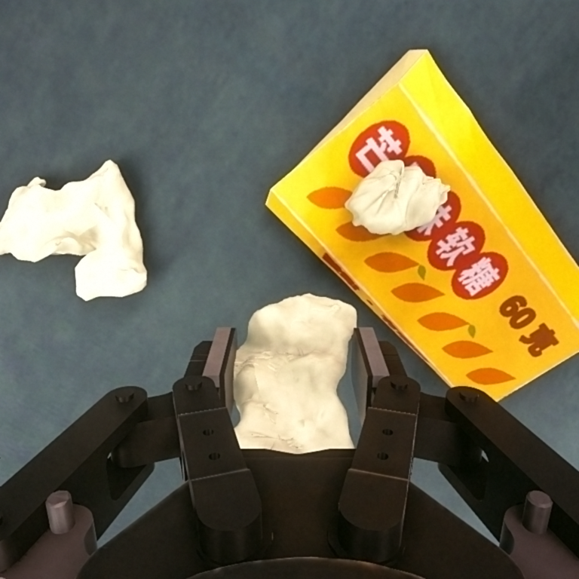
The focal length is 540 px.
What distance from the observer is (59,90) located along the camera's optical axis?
0.23 meters

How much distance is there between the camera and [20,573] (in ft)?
0.34

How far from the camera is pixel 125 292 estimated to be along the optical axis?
9.44 inches

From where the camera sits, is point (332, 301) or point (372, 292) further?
point (372, 292)

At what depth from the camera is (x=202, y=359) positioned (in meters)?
0.18

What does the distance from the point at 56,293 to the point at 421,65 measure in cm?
19.7

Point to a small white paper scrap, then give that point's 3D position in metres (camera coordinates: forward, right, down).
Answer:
(402,191), at (0.210, 0.044, -0.038)

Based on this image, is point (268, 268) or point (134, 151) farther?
point (268, 268)

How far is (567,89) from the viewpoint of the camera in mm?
234

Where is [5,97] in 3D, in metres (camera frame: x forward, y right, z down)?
(0.234, -0.123, -0.083)

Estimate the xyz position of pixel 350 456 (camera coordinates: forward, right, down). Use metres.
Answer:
(0.129, 0.015, 0.040)

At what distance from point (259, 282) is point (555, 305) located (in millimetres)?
136

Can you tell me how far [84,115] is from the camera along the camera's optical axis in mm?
237

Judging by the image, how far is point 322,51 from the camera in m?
0.23

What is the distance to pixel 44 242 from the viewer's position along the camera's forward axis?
0.24m

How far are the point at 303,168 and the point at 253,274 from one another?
0.06 metres

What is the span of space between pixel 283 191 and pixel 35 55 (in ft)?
0.39

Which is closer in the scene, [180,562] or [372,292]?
[180,562]
